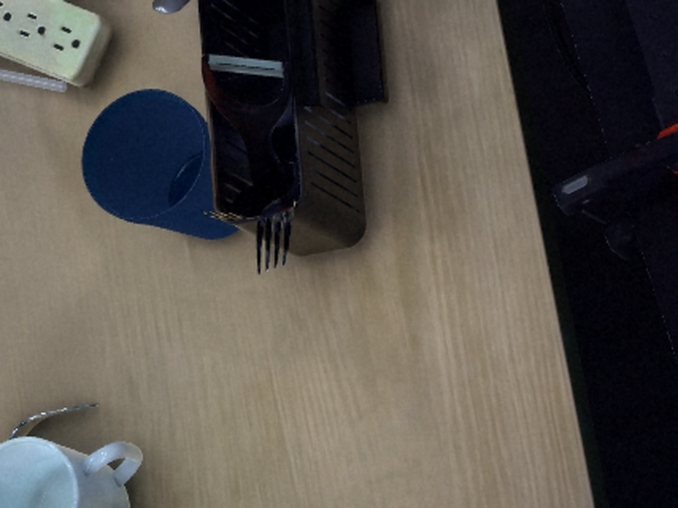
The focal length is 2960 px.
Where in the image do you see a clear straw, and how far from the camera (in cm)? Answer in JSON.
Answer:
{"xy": [13, 78], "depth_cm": 202.6}

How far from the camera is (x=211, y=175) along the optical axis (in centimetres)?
183.8

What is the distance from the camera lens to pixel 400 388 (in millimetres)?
1885

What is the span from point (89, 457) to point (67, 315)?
146 millimetres

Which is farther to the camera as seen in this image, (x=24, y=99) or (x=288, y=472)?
(x=24, y=99)

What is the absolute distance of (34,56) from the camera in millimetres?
2000

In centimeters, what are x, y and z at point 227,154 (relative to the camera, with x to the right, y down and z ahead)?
(-7.0, -6.2, 186.3)

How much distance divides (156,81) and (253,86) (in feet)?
0.485

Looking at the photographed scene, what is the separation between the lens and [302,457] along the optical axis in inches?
74.76

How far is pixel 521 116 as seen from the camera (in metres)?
1.900

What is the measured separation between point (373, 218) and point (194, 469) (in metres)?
0.200

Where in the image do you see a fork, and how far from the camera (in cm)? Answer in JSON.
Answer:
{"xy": [288, 203], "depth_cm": 180.7}

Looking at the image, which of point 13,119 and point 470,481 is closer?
point 470,481

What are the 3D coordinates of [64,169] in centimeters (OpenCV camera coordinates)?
(-18.6, -5.8, 200.5)

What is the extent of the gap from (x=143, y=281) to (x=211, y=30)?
19.1cm

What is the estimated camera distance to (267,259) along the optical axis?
70.22 inches

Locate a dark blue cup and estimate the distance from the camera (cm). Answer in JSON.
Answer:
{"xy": [173, 154], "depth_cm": 194.8}

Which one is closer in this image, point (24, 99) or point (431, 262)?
point (431, 262)

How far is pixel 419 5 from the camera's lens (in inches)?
76.23

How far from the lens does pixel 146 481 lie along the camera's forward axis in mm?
1935
